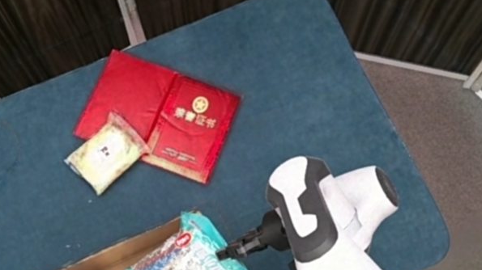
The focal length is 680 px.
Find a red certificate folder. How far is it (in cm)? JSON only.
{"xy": [178, 128], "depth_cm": 149.2}
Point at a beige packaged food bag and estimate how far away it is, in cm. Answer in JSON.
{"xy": [114, 153], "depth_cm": 145.7}
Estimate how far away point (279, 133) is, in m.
1.482
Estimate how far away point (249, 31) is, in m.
1.551
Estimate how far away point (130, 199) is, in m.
1.462
